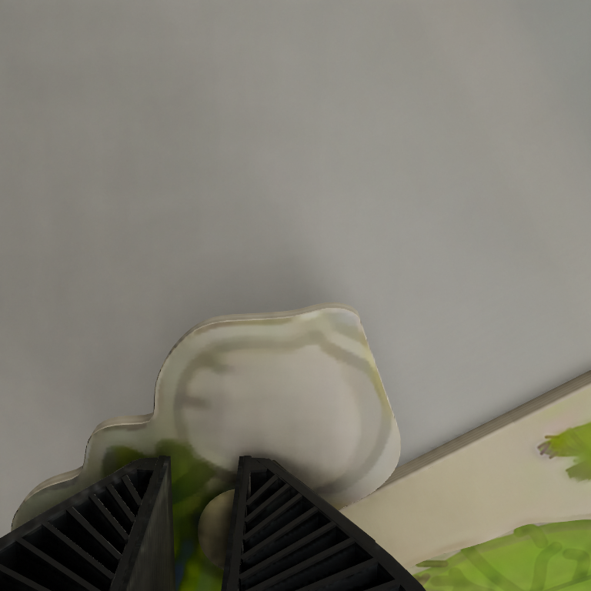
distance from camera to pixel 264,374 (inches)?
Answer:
4.1
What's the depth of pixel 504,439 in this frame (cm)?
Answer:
14.9
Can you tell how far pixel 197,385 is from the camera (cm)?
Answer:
10.4
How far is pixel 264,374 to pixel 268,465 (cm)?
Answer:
1.3
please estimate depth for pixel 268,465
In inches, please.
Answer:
4.0
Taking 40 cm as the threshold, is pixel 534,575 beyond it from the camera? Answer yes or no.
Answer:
no
